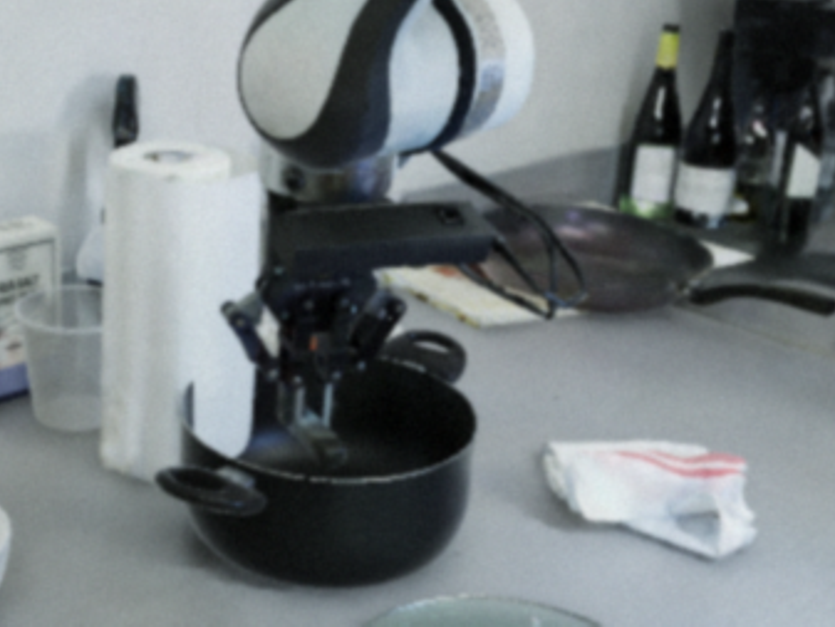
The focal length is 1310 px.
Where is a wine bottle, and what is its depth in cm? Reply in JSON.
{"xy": [645, 189], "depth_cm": 196.1}
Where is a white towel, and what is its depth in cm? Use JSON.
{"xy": [593, 472], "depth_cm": 110.2}
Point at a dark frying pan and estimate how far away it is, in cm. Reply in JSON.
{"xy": [652, 251], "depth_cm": 175.5}
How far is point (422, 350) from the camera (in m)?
1.184
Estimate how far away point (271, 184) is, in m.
0.832
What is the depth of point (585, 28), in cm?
191.2
